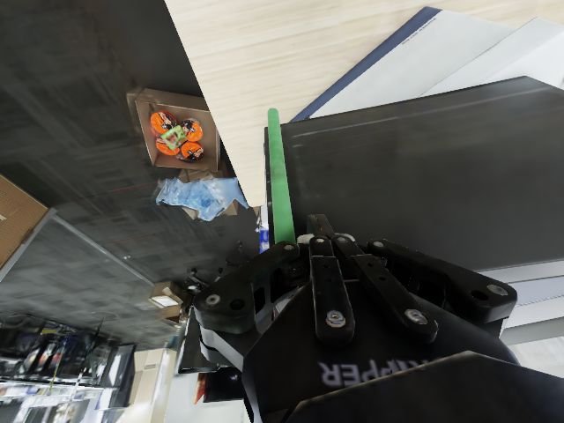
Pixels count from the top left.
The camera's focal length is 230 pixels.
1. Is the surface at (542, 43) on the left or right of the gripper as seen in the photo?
right
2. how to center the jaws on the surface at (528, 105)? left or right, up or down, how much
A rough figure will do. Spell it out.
twenty-five centimetres to the right, nine centimetres up
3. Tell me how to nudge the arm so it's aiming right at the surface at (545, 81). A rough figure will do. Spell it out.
thirty-four centimetres to the right, thirteen centimetres up
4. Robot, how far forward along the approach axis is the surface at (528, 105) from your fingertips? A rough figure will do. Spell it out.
eleven centimetres
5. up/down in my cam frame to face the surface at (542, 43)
up
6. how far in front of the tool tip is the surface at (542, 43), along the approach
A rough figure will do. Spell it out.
sixteen centimetres
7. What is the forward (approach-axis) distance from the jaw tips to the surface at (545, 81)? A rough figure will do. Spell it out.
eighteen centimetres
